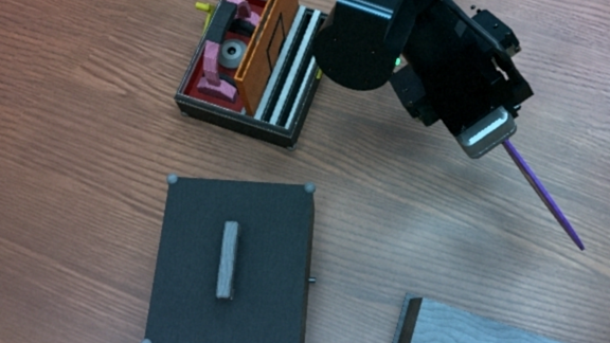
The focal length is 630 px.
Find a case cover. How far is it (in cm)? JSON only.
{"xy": [221, 290], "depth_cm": 55.8}
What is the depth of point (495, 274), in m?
0.70
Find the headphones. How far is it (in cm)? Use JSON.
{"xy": [223, 18], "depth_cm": 66.9}
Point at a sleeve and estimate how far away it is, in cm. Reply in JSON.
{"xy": [265, 48], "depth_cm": 65.4}
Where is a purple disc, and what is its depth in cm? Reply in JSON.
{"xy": [575, 236], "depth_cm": 51.6}
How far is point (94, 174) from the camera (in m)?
0.73
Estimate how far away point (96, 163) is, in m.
0.73
